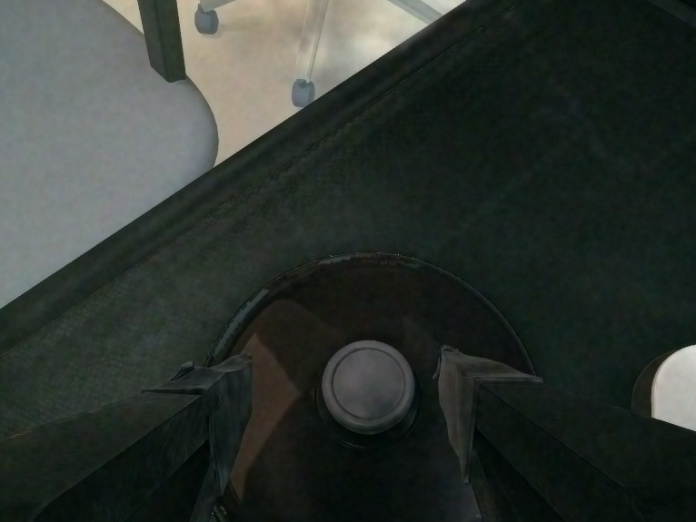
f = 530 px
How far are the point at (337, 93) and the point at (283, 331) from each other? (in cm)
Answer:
12.6 centimeters
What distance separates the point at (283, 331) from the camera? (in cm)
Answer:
17.6 centimeters
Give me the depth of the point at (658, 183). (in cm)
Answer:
21.9 centimeters
